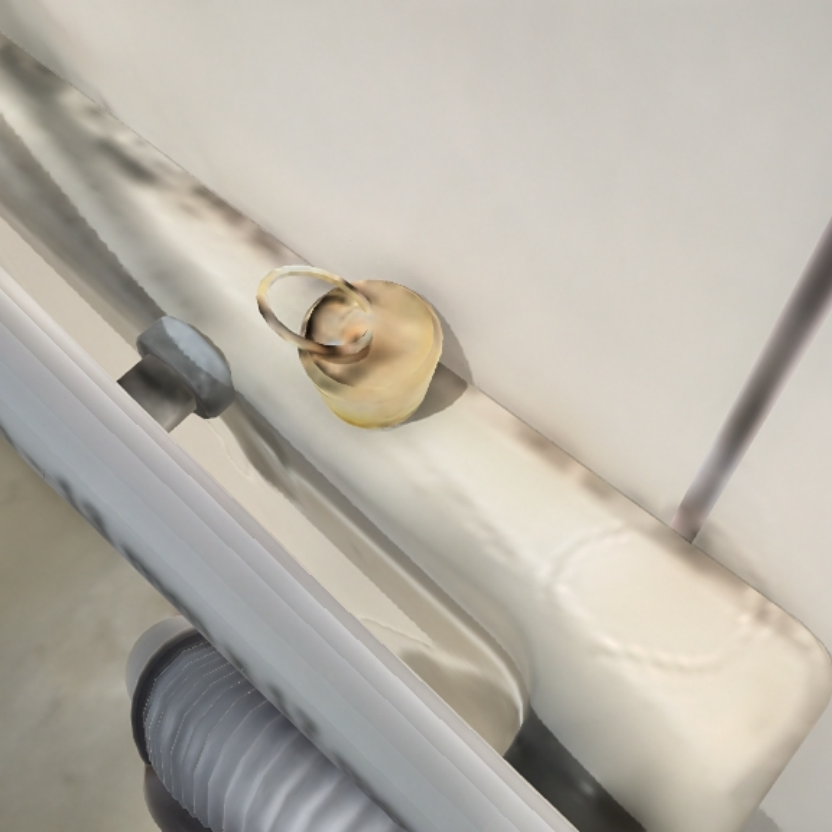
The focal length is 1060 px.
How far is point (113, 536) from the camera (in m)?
0.138
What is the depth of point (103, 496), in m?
0.136
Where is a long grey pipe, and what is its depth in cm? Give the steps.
Pixel: (224, 566)
Endpoints: (156, 590), (241, 503)
Size in pixels = √((241 − 156)² + (590 − 503)²) = 122 px
Real size ≈ 1.6 cm
Distance from the camera = focal length × real size ÷ size in pixels = 1060 × 1.6 ÷ 122 = 13.9 cm
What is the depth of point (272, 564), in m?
0.139
